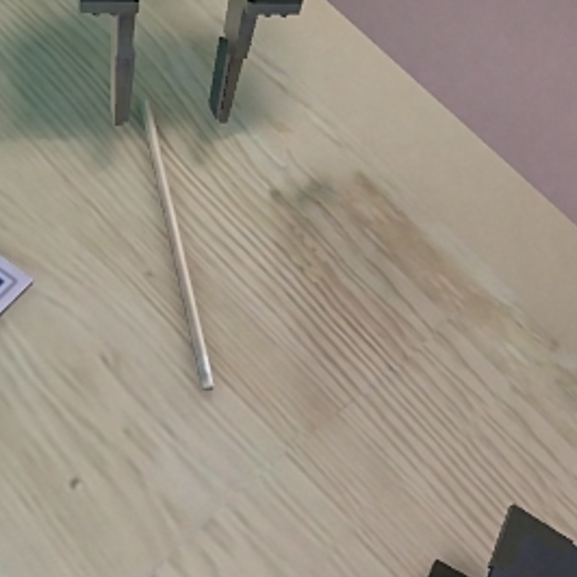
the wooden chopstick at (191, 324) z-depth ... 0.54 meters
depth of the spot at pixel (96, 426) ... 0.51 meters
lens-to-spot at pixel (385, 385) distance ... 0.56 meters
